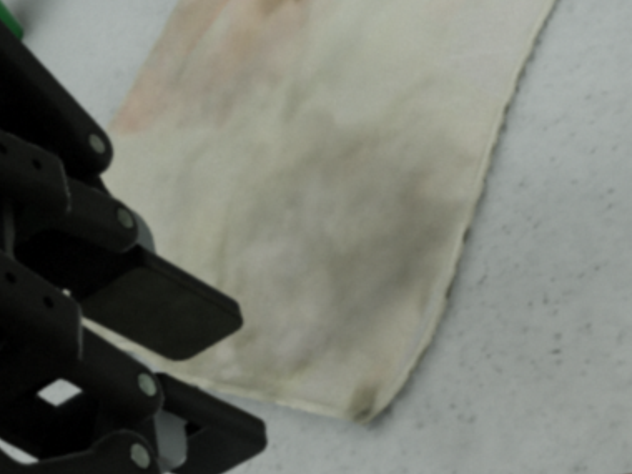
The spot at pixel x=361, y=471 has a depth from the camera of 17 inches.
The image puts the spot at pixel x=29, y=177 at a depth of 10 inches.
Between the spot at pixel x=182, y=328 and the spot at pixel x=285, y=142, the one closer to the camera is the spot at pixel x=182, y=328.
